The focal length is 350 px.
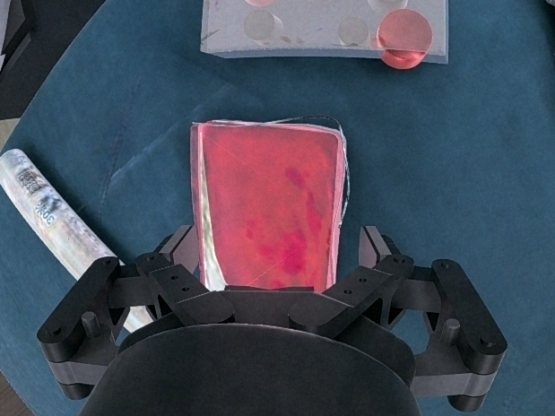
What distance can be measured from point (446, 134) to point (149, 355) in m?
0.174

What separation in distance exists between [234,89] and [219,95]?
0.010 m

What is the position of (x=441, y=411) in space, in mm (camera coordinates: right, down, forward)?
(127, 165, 220)

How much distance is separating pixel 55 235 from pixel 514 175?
309 mm

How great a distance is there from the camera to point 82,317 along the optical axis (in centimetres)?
9.3

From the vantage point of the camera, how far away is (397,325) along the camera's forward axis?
0.207 metres

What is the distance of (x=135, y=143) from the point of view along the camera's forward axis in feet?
0.722

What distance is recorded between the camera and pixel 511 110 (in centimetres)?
15.3

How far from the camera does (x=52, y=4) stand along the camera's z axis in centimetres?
25.9

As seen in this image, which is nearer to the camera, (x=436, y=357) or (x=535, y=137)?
(x=436, y=357)

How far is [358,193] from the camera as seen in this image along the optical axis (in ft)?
0.624

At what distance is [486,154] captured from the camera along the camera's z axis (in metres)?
0.164

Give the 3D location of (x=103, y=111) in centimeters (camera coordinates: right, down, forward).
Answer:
(-12.6, -6.7, 22.1)

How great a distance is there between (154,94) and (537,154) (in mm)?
237

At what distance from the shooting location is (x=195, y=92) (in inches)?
7.81

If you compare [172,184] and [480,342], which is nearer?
[480,342]

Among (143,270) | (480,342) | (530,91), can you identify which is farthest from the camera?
(530,91)
